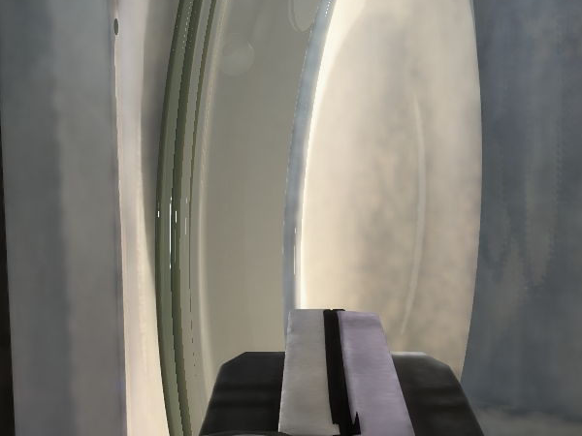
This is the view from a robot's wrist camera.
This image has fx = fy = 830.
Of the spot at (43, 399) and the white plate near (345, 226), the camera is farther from the white plate near (345, 226).
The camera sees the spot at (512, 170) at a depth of 0.390 m.
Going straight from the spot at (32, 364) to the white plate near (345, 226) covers 0.094 m.
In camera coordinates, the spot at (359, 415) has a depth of 0.066 m.
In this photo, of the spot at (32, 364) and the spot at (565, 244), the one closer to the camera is the spot at (32, 364).
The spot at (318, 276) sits 0.212 m from the camera.
